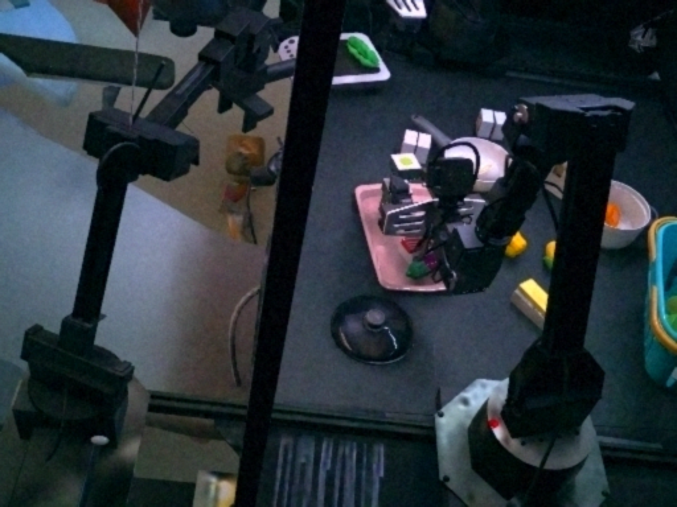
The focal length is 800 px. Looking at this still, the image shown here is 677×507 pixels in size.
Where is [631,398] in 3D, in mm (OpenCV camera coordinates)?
(401, 198, 1093)

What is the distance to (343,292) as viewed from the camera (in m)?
1.144

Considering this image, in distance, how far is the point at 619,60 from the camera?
1.697 m

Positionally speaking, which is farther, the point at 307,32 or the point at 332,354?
the point at 332,354

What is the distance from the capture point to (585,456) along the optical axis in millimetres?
876

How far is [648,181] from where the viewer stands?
142.6 cm

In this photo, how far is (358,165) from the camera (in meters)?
1.336

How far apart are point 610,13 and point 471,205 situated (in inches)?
33.36

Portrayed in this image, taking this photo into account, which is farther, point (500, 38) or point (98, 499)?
point (500, 38)

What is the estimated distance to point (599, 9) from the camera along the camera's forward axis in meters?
1.706

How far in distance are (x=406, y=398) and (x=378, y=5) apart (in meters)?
0.969

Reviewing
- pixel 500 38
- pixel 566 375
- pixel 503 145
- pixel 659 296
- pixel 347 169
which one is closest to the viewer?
pixel 566 375

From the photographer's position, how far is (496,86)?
155.7 cm

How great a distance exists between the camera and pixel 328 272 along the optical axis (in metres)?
1.165

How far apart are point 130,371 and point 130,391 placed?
137 mm

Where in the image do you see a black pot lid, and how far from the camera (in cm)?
[373,326], 107.9 cm

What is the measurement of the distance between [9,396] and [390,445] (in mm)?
557

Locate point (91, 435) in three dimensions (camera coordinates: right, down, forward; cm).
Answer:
(-27.0, 19.9, 87.2)
